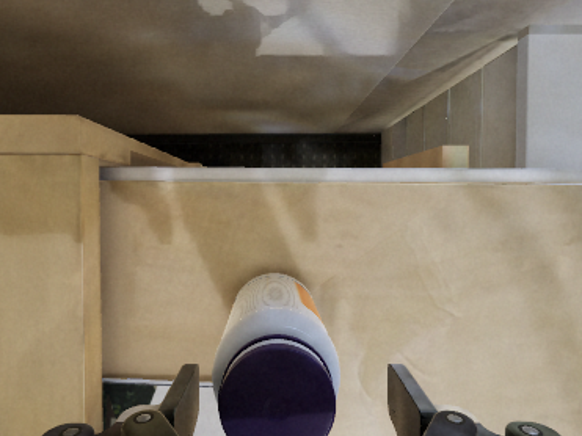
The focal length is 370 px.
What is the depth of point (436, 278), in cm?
22.8
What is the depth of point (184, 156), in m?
0.911
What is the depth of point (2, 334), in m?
0.188
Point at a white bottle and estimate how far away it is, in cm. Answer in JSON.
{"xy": [248, 328], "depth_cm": 13.7}
